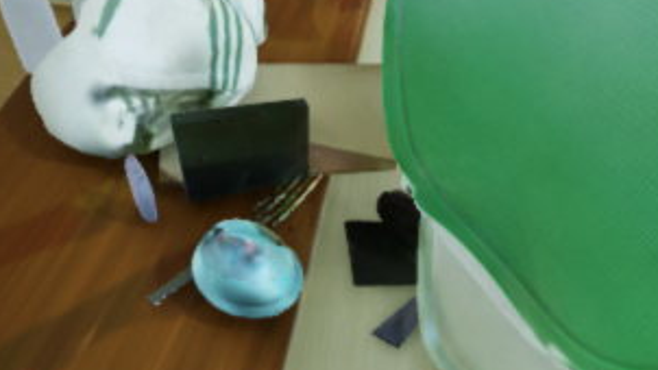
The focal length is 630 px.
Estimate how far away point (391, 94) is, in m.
0.37
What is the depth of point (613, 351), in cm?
27.8
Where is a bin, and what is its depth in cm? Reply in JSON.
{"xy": [641, 33], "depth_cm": 23.9}
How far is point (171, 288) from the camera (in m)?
0.44
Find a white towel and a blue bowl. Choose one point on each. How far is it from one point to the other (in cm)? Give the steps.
White towel: at (184, 57), depth ≈ 49.3 cm
Blue bowl: at (273, 281), depth ≈ 39.4 cm
Gap in the image plane ≈ 17.9 cm
Depth gap = 49.3 − 39.4 = 9.9 cm
Distance = √(gap in the image plane² + depth gap²) = √(17.9² + 9.9²) = 20.5 cm
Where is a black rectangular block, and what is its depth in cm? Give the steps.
Location: (273, 144)
Opposite edges: (178, 158), (309, 132)
Apparent size = √((309 − 178)² + (158 − 132)²) = 134 px
Real size ≈ 9.7 cm
Depth = focal length × real size / apparent size = 630 × 9.7 / 134 = 45.6 cm
